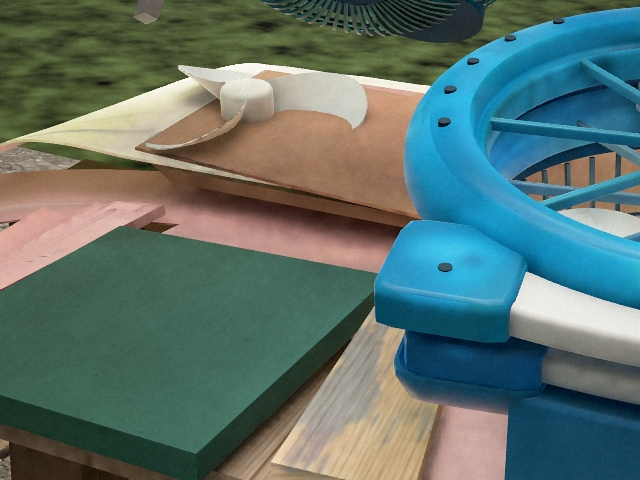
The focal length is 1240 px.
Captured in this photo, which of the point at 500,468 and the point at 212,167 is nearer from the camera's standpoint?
the point at 500,468

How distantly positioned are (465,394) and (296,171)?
1.397ft

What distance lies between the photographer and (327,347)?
27.73 inches

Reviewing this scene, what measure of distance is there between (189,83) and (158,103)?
0.054 m

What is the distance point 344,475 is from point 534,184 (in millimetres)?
161

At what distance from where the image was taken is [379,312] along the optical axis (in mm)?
465

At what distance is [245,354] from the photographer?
2.222 ft

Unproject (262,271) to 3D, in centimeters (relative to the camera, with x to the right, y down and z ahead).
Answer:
(-3.6, 2.0, 77.5)

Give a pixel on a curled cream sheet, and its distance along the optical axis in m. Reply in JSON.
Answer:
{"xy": [89, 134], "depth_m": 0.960}

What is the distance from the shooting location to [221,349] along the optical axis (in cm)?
68.2

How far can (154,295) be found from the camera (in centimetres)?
74.2

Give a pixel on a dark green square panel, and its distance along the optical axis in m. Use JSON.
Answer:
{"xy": [82, 343], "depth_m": 0.687}

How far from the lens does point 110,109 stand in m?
1.033

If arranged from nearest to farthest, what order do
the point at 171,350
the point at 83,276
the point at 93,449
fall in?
the point at 93,449
the point at 171,350
the point at 83,276

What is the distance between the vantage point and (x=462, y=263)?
1.537 feet

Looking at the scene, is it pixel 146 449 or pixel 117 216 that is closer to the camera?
pixel 146 449

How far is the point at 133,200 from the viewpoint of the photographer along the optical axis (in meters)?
0.945

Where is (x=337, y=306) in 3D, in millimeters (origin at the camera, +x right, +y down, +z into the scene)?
(10, 39, 732)

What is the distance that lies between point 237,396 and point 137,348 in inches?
3.01
